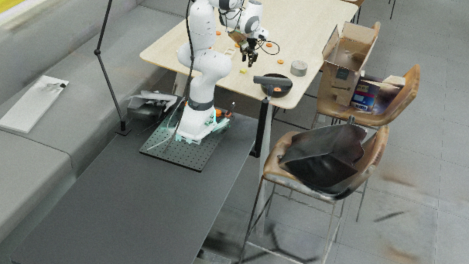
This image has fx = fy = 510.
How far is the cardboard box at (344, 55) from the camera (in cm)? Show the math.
Real size ≈ 51.3 cm
Edges: (327, 99), (357, 24)
Apparent size = √((357 − 327)² + (99 − 24)²) = 81 px
Distance from the camera = focal length × real size / apparent size = 510 × 51.3 / 81 = 323.0 cm
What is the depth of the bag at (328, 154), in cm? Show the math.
Real size ≈ 39.8 cm
Edges: (284, 170), (360, 144)
Apparent size = √((360 − 284)² + (170 − 144)²) = 80 px
Distance from the camera = focal length × real size / apparent size = 510 × 39.8 / 80 = 253.7 cm
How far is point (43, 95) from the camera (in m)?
2.747
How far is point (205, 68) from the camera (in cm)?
222.7
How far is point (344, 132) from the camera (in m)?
2.557
